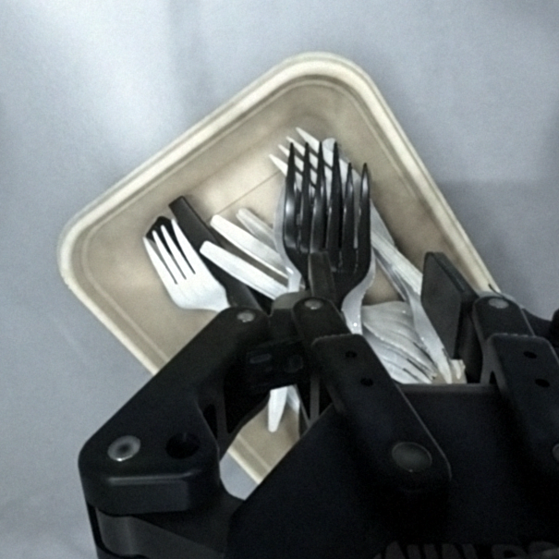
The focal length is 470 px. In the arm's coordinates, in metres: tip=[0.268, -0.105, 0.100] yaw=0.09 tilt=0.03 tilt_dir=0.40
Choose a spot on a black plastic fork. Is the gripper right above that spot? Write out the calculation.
Black plastic fork: at (349, 268)
Going straight down, the gripper lands at: (357, 240)
Gap right in the image: about -0.003 m
Gap up in the image: about -0.013 m
Image right, in the arm's axes = (cos(yaw), sin(yaw)) = (cos(0.09), sin(0.09)) = (0.996, 0.090)
Image up, in the arm's axes = (-sin(yaw), cos(yaw)) = (-0.090, 0.996)
Move = gap right * image right + gap up * image up = -0.003 * (0.996, 0.090) + (-0.013) * (-0.090, 0.996) = (-0.002, -0.013) m
Goal = tip + move = (0.268, -0.105) + (-0.002, -0.013) = (0.266, -0.118) m
Length of the move = sqrt((-0.002)^2 + (-0.013)^2) = 0.013 m
Lined up (within 0.02 m)? 0.013 < 0.02, so yes
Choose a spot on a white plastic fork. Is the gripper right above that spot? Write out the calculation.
White plastic fork: at (400, 319)
Going straight down, the gripper lands at: (357, 240)
Gap right in the image: about 0.027 m
Gap up in the image: about -0.050 m
Image right, in the arm's axes = (cos(yaw), sin(yaw)) = (cos(0.09), sin(0.09)) = (0.996, 0.090)
Image up, in the arm's axes = (-sin(yaw), cos(yaw)) = (-0.090, 0.996)
Move = gap right * image right + gap up * image up = 0.027 * (0.996, 0.090) + (-0.050) * (-0.090, 0.996) = (0.031, -0.047) m
Goal = tip + move = (0.268, -0.105) + (0.031, -0.047) = (0.299, -0.152) m
Length of the move = sqrt(0.031^2 + (-0.047)^2) = 0.056 m
Lined up (within 0.02 m)? 0.056 >= 0.02, so no
